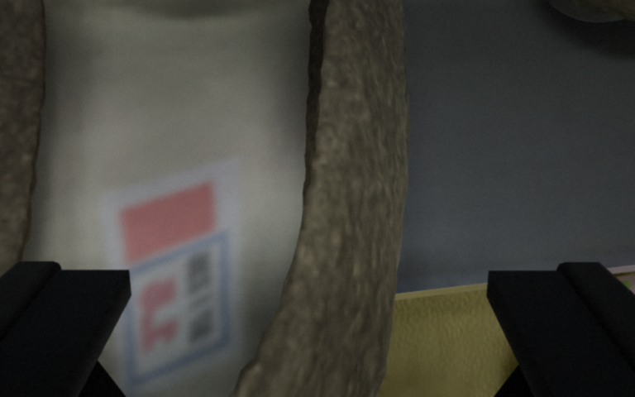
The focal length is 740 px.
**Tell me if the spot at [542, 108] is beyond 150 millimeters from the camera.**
Yep

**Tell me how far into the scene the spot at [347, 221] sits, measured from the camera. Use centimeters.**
11.2 centimeters

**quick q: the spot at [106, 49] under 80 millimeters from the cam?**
Nope

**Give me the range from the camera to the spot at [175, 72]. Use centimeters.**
16.5 centimeters

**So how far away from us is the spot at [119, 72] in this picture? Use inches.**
6.4 inches

